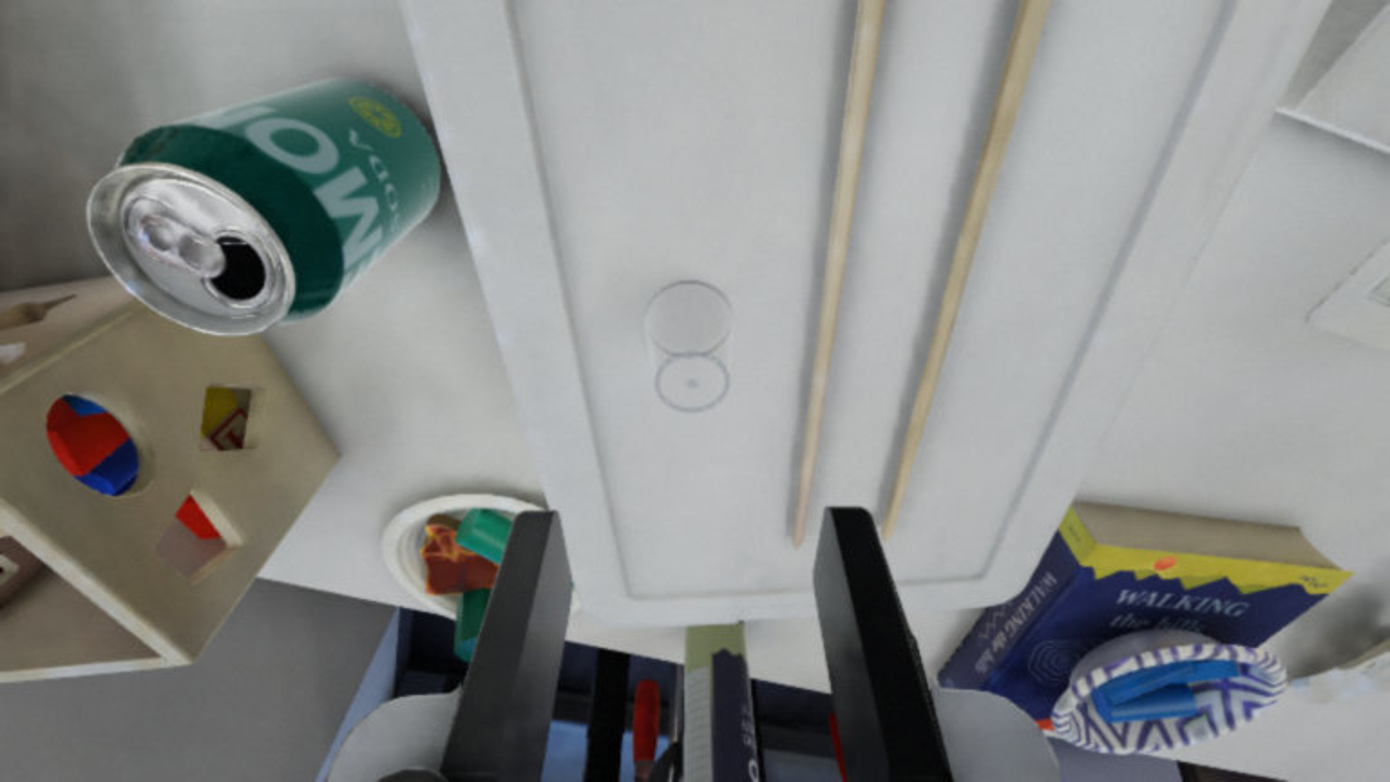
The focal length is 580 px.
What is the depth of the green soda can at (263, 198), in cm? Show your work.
Real size ≈ 6.9 cm
Edges: (237, 105), (299, 322)
Size in the image = √((299 - 237)² + (322 - 105)²) = 226 px
Depth = focal length · real size / size in the image = 580 · 6.9 / 226 = 17.7 cm
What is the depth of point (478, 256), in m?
0.156
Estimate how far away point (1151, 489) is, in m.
0.405
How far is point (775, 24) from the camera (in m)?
0.128
